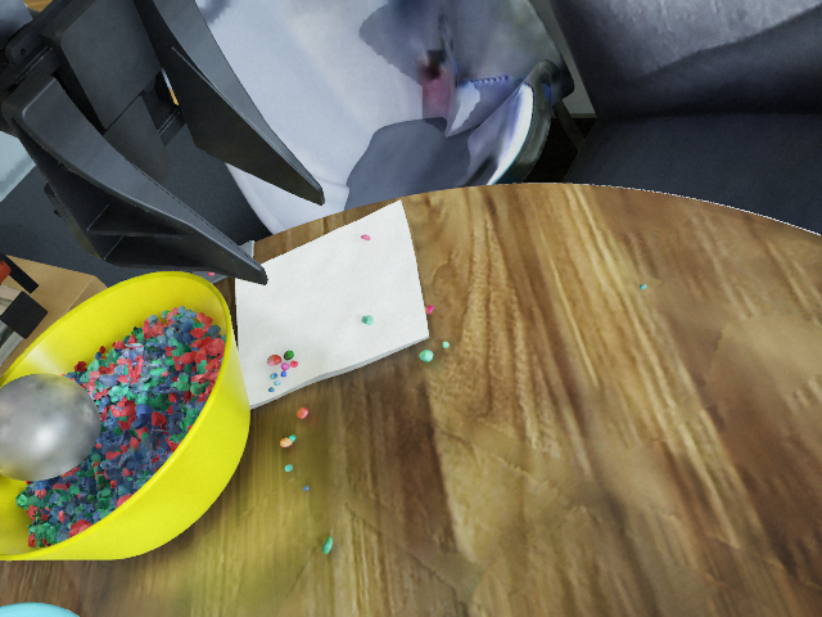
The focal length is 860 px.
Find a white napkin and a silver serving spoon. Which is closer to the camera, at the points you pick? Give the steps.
White napkin: at (352, 277), depth: about 52.2 cm
Silver serving spoon: at (37, 420), depth: about 45.0 cm
Depths: 45.0 < 52.2
Closer: silver serving spoon
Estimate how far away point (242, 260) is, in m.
0.370
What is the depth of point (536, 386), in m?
0.412
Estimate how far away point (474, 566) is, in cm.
36.6
